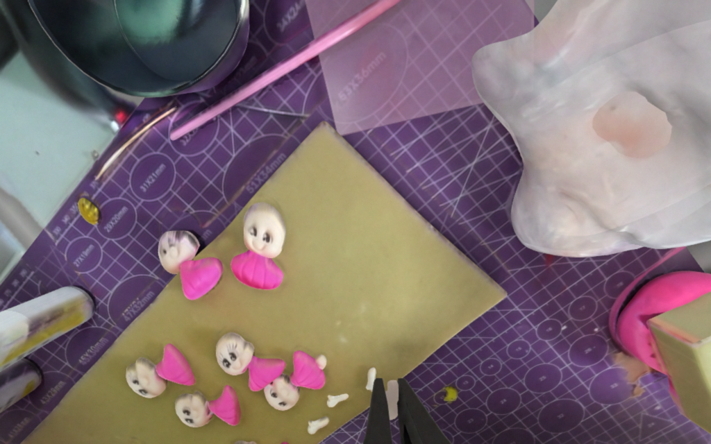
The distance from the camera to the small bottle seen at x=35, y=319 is 124 millimeters.
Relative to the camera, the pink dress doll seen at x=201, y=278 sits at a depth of 131 millimeters.
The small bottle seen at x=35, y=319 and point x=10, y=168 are 87 millimeters apart.
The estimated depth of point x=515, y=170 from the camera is 131 millimeters.
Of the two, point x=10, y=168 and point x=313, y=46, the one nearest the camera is point x=313, y=46.
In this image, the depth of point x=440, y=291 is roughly 138 millimeters.
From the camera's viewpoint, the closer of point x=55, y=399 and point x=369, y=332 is point x=369, y=332.
